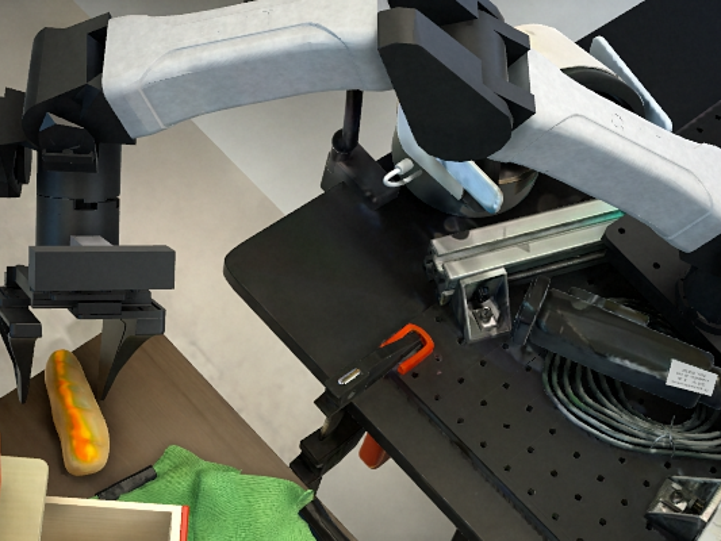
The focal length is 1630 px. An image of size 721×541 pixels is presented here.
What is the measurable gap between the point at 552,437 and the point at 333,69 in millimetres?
377

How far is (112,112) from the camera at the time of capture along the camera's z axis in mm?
1034

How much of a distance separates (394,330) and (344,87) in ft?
1.018

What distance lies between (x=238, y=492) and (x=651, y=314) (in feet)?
1.206

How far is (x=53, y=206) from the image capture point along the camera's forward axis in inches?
43.52

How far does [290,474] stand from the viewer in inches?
47.49

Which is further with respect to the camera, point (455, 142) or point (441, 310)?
point (441, 310)

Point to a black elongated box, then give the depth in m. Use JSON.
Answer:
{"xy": [618, 340], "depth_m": 1.228}

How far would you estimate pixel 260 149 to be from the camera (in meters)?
2.292

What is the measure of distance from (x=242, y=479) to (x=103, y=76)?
0.331m

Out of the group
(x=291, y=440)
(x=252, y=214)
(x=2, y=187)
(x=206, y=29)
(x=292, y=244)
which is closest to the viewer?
(x=206, y=29)

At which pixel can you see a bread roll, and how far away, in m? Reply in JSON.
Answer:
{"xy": [76, 413], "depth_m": 1.180}

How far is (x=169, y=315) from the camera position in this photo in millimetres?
2111

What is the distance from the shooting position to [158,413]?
1217 mm

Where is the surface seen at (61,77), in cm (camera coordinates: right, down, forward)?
(-18.9, -12.2, 103.5)

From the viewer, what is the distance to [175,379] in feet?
4.054

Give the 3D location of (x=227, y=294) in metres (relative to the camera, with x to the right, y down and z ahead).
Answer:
(-0.174, 0.031, 2.145)

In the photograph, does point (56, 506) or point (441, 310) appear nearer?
point (56, 506)

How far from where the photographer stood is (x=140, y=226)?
218.3 cm
